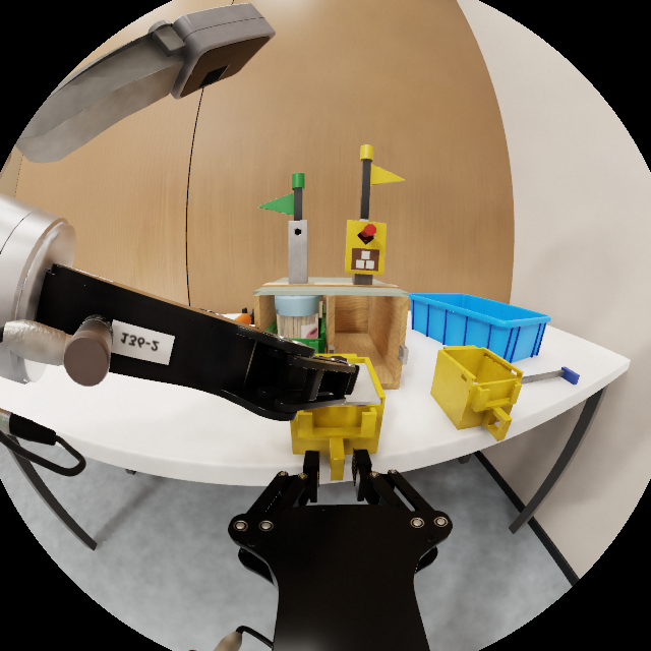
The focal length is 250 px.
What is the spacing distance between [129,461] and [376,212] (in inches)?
26.11

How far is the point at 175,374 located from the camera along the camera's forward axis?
0.223 feet

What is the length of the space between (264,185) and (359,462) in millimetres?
607

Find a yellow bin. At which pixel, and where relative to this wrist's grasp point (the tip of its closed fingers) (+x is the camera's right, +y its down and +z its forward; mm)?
(450, 366), offset (104, -47, 57)

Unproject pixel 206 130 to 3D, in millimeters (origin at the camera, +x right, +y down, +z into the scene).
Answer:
(-315, -517, 461)

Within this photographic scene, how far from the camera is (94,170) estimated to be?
0.42 metres

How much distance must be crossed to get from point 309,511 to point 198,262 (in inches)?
24.25

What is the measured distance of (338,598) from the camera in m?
0.04

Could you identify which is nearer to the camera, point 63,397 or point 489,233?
point 63,397

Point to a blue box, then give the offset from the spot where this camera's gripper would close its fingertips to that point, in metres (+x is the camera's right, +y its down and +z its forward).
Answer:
[518,330], offset (0.263, -0.077, 0.132)

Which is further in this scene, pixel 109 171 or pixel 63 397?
pixel 109 171

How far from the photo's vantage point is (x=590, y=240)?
13.41 inches

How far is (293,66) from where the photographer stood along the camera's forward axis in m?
0.43

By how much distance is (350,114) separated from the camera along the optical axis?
19.49 inches

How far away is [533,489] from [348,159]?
113.9cm

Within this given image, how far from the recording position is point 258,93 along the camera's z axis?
1.464 ft

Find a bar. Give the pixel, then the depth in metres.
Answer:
[536, 377], 0.230 metres

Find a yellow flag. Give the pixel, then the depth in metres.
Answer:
(371,175), 0.235 metres

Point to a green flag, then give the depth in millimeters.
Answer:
[295, 206], 243 millimeters

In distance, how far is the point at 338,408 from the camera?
0.15 m

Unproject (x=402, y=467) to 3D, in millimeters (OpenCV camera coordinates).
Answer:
(59, 109, 163)

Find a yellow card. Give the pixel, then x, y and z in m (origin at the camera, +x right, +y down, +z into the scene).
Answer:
(356,263), at (0.031, -0.061, 0.241)

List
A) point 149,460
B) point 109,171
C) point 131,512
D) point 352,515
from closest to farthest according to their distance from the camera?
1. point 352,515
2. point 149,460
3. point 109,171
4. point 131,512
